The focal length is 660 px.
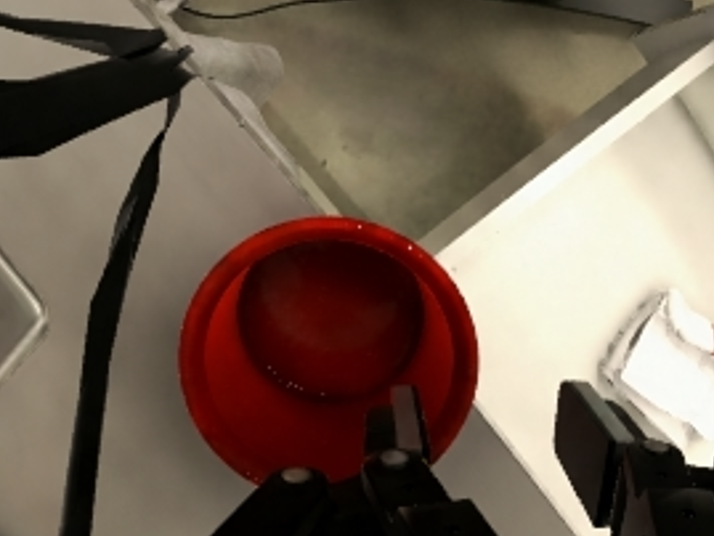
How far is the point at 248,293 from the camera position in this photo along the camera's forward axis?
10.57 inches

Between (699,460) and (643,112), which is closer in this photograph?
(643,112)

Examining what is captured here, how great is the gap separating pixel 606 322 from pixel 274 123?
2.338 feet

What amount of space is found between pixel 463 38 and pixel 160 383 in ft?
3.361

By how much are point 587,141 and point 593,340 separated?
0.784ft

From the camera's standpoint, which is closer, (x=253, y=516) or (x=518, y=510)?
(x=253, y=516)

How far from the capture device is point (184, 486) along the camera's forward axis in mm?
286

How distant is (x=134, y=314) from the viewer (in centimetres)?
27.3

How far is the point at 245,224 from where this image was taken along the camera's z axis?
26.8 centimetres

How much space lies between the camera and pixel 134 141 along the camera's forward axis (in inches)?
10.28

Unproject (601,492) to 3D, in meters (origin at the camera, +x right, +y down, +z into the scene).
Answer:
(0.053, 0.046, 0.129)

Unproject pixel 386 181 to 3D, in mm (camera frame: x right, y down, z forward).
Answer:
(52, -155, 1186)

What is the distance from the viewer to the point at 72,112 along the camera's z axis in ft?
0.145

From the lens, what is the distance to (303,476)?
113mm

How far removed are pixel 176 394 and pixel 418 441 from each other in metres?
0.176

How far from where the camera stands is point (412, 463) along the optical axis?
0.119m

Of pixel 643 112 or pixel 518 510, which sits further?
pixel 643 112
